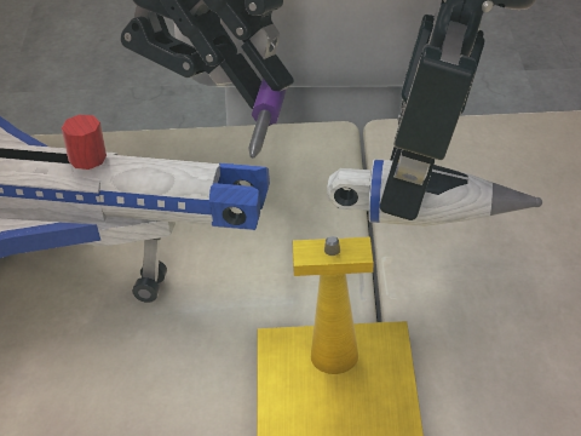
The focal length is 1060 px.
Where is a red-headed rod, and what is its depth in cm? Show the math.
Position in the image: (88, 143)
Endpoints: (78, 115), (90, 169)
Apparent span = √((90 - 78)² + (169 - 115)²) = 55 px
Physical span ≈ 3.1 cm
Depth = focal length × physical span / apparent span = 1060 × 3.1 / 55 = 59.7 cm
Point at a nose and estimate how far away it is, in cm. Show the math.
Position in the image: (472, 191)
Endpoints: (327, 187), (541, 202)
Apparent span = √((541 - 327)² + (202 - 187)²) = 215 px
Physical span ≈ 12.1 cm
Depth = focal length × physical span / apparent span = 1060 × 12.1 / 215 = 59.7 cm
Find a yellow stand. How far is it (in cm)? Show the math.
Position in the image: (333, 368)
Endpoints: (256, 336), (409, 336)
Apparent span = 409 - 256 = 153 px
Physical span ≈ 9.0 cm
Depth = focal length × physical span / apparent span = 1060 × 9.0 / 153 = 62.4 cm
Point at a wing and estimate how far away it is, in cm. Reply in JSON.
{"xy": [24, 239], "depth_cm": 60.7}
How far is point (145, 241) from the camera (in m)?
0.644
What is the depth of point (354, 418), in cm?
58.3
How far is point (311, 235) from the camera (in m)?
0.716
